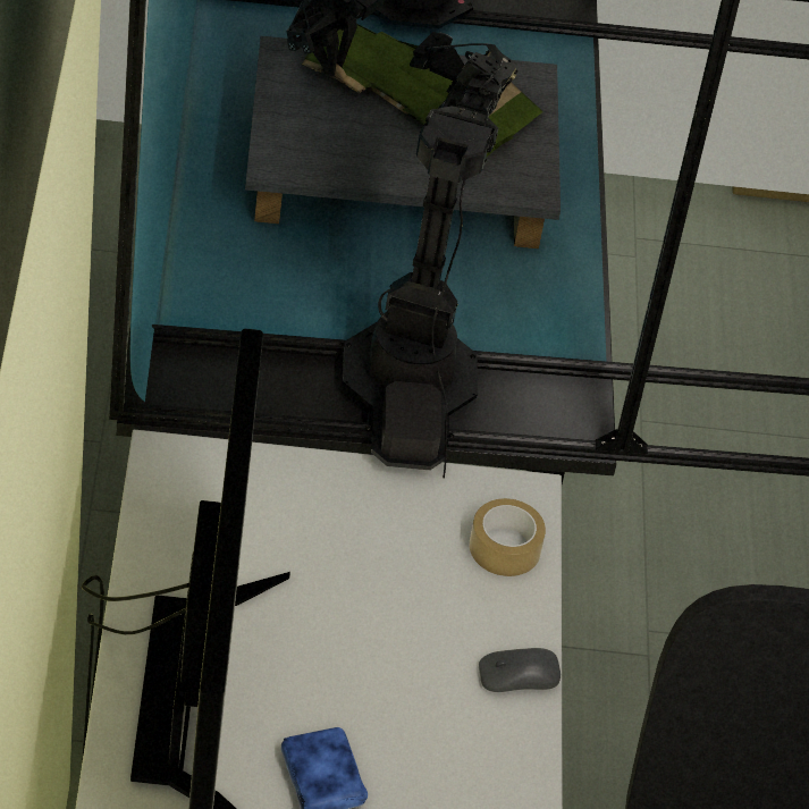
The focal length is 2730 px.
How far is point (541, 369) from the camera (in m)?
4.20
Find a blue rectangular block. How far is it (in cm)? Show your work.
Position in the image: (335, 777)
Endpoints: (291, 782), (355, 761)
Apparent span = √((355 - 291)² + (782 - 761)²) = 67 px
Real span ≈ 8.9 cm
Depth = focal length · real span / apparent span = 2730 · 8.9 / 67 = 362.6 cm
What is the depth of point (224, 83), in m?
4.64
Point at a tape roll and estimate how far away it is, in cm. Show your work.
Position in the image: (487, 557)
Endpoints: (499, 575), (514, 499)
Apparent span = √((514 - 499)² + (575 - 499)²) = 77 px
Real span ≈ 11.5 cm
Depth = focal length · real span / apparent span = 2730 · 11.5 / 77 = 407.7 cm
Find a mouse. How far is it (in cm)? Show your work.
Position in the image: (527, 676)
Endpoints: (479, 671), (559, 667)
Apparent span = √((559 - 479)² + (671 - 667)²) = 80 px
Real span ≈ 10.9 cm
Depth = focal length · real span / apparent span = 2730 · 10.9 / 80 = 372.0 cm
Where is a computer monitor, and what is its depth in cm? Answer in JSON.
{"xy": [201, 654], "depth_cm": 351.2}
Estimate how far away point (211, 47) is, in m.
4.70
